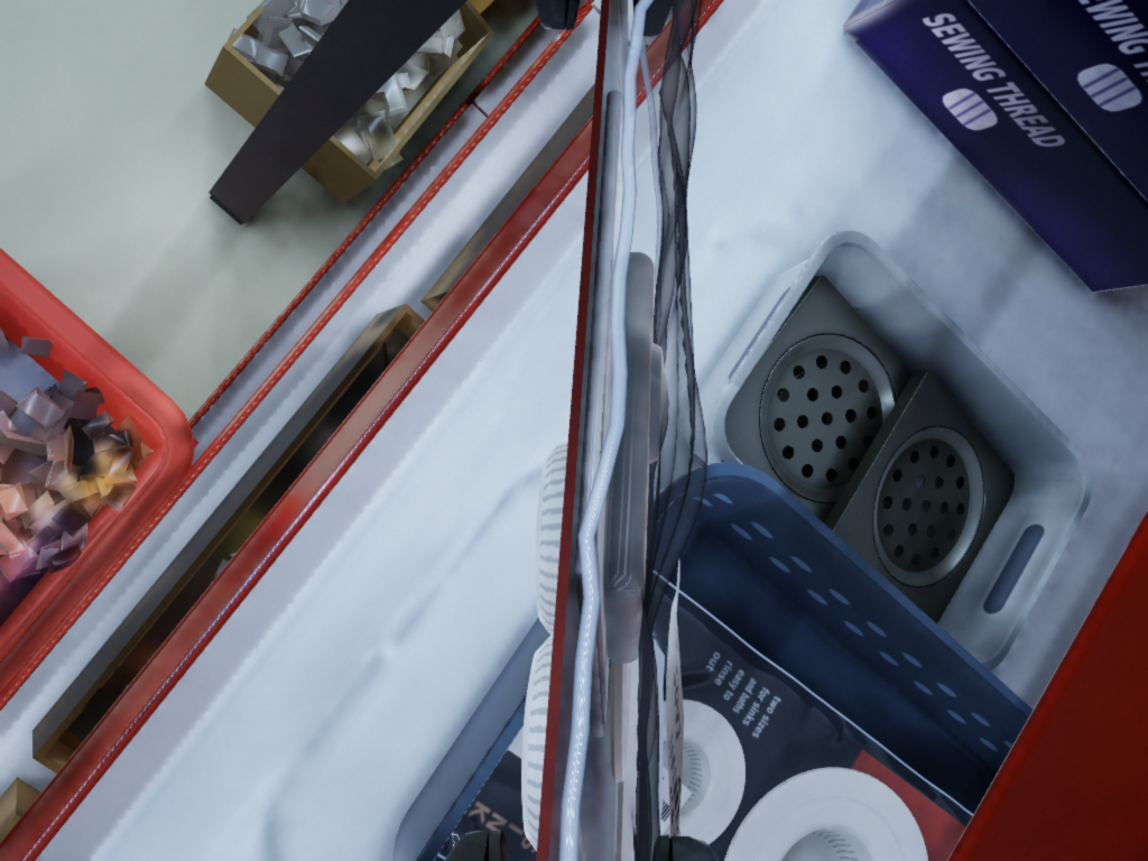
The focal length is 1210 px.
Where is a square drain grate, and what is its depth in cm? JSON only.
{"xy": [859, 502], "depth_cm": 56.5}
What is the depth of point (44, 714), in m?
0.75
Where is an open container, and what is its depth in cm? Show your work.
Position in the image: (196, 549)
Edges: (37, 761), (407, 305)
Size in pixels = sqrt((407 - 37)^2 + (761 - 305)^2) = 587 px
Physical size ≈ 34.5 cm
Depth = focal length * physical size / size in pixels = 1210 * 34.5 / 587 = 71.1 cm
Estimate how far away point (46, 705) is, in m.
0.75
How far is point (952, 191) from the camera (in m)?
0.63
